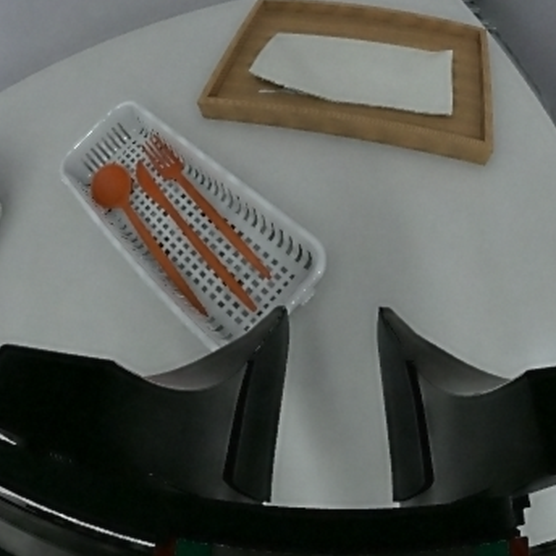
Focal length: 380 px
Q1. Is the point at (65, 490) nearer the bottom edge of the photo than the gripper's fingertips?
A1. yes

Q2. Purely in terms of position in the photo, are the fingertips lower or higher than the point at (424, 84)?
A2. lower

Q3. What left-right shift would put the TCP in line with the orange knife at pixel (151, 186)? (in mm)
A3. left: 166 mm

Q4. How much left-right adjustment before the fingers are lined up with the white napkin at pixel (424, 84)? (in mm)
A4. right: 91 mm

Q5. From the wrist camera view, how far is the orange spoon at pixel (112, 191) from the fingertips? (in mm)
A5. approximately 284 mm

